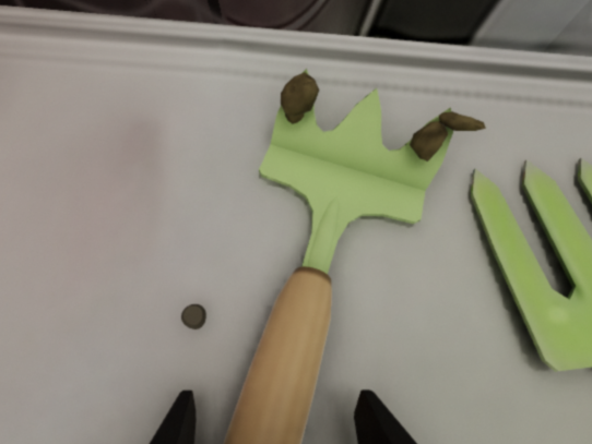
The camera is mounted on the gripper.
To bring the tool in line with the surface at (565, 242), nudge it right.
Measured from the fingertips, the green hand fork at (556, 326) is 10.5 cm away.
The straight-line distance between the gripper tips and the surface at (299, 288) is 3.6 cm.
